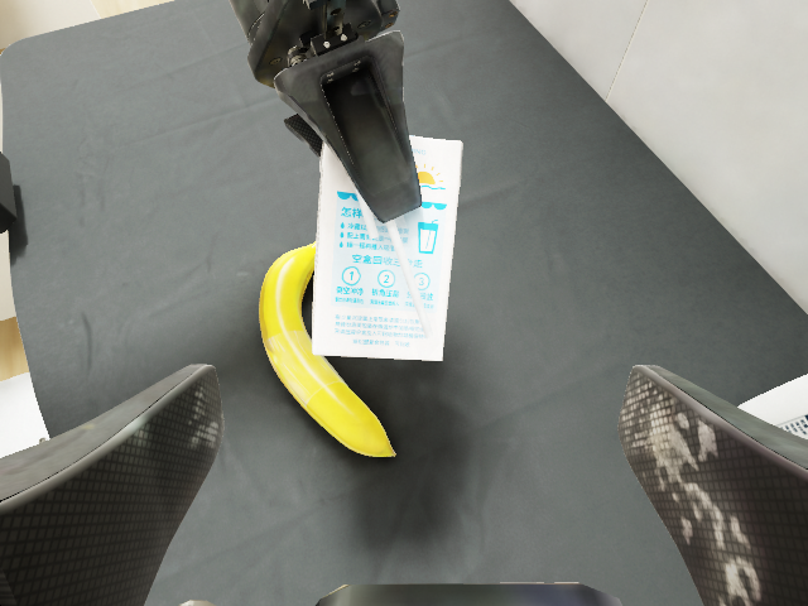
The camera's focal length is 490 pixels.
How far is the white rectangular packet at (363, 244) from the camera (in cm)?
22.7
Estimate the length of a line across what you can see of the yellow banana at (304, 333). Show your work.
Real span ≈ 15.6 cm
Opposite edges: (276, 260), (348, 448)
Span in the image = √((348 - 276)² + (448 - 260)²) = 201 px
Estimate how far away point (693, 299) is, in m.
0.409
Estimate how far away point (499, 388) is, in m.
0.375
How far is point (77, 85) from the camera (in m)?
0.548
